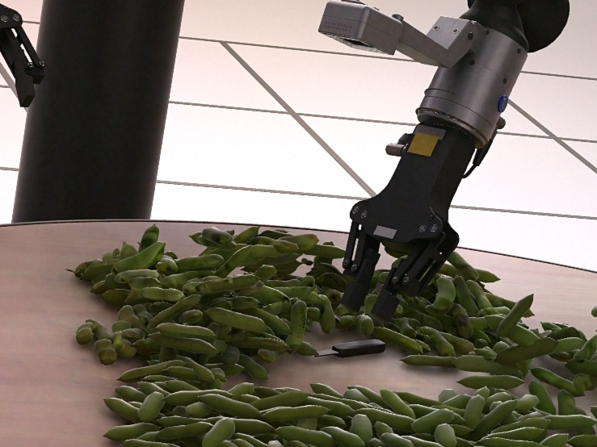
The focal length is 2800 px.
Let me know the depth of the small knife @ (351, 349). (in meters) Roughly is fine. 2.0
Of the two, the point at (121, 18) and the point at (73, 279), which is closest to the camera? point at (73, 279)
Which is further into the scene, the point at (282, 406) or the point at (82, 187)? point at (82, 187)
I'd like the distance from the camera to the point at (97, 239). (in meters) Roughly is fine. 2.2
Need depth of the point at (404, 282) from the camera. (in meters) Roughly is fine. 2.0
How far into the scene is the point at (179, 349), counting from the camera? (in meters) Roughly is fine. 1.9
